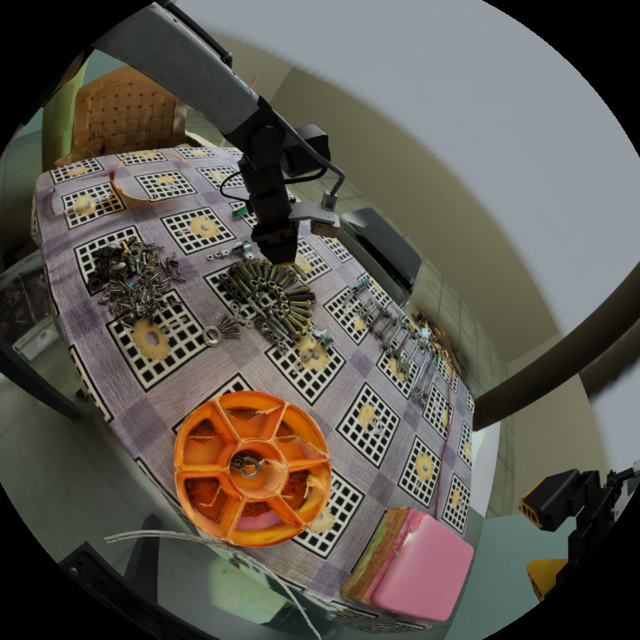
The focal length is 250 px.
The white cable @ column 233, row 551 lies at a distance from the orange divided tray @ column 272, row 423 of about 0.19 meters.
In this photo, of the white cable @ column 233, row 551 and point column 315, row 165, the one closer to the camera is the white cable @ column 233, row 551.
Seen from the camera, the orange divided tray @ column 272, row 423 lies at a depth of 0.30 meters.
